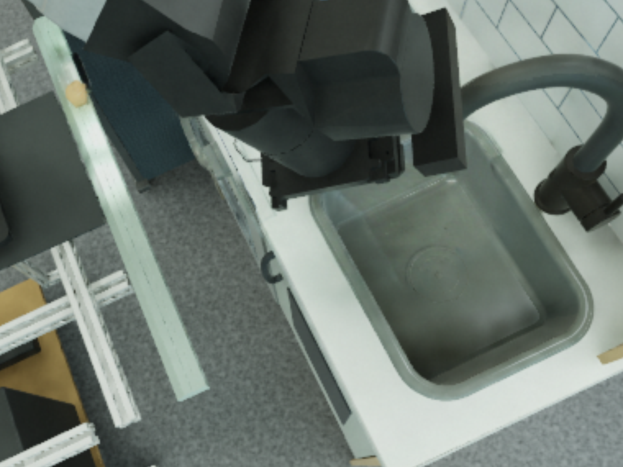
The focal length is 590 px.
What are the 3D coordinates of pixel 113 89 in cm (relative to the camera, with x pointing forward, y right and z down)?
(101.1, -34.3, -24.7)

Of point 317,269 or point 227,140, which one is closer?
point 317,269

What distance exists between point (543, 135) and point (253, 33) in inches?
14.86

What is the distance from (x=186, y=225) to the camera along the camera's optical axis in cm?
126.0

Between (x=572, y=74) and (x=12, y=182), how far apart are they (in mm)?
501

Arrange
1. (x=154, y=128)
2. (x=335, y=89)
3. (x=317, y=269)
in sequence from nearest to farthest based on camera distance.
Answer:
(x=335, y=89)
(x=317, y=269)
(x=154, y=128)

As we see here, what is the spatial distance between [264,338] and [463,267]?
631mm

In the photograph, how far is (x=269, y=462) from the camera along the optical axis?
107.4cm

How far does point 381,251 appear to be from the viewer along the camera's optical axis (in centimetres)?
61.9

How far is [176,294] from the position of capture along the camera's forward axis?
1.201m

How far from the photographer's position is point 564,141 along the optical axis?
1.870 ft

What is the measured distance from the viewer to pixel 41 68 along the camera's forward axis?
4.664 feet

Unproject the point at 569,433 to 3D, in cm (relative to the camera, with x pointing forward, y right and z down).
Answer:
(109.5, 46.8, 36.9)

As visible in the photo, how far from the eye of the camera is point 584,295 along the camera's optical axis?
52.9 centimetres

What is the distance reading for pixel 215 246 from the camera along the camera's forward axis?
1.241 metres

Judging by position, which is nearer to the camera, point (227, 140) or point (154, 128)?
point (227, 140)

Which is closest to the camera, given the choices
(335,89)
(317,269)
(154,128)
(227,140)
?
(335,89)

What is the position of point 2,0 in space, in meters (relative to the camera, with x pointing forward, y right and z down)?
(1.502, -0.797, -0.596)

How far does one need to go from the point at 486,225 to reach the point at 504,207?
1.67 inches

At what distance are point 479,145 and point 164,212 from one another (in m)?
0.837

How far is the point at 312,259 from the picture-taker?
1.801 feet

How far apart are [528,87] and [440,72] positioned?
0.078 meters
